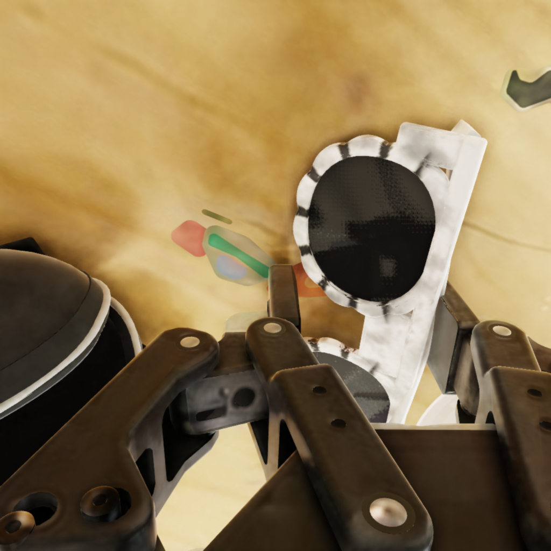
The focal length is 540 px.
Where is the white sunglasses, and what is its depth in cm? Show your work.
Location: (379, 238)
Opposite edges: (294, 237), (447, 279)
Span in pixels = sqrt((447 - 294)^2 + (279 - 237)^2) = 159 px
Actual span: about 4.4 cm
Distance from the camera = focal length * actual span / span in pixels = 540 * 4.4 / 159 = 14.9 cm
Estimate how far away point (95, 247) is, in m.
0.16
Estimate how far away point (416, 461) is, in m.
0.09
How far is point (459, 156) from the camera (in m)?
0.13
